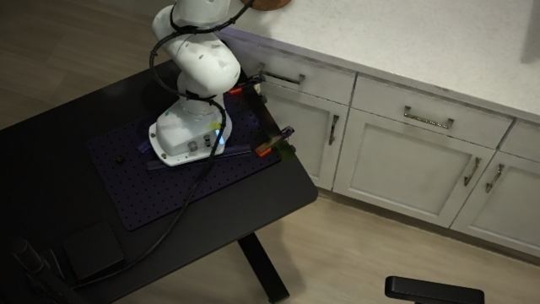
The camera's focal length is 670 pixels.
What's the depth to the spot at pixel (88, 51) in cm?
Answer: Approx. 307 centimetres
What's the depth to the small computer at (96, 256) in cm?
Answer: Approx. 164 centimetres
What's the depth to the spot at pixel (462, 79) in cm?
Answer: Approx. 186 centimetres
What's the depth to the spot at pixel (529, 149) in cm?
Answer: Approx. 196 centimetres
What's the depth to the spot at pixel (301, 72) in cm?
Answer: Approx. 203 centimetres
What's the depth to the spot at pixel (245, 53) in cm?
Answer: Approx. 205 centimetres
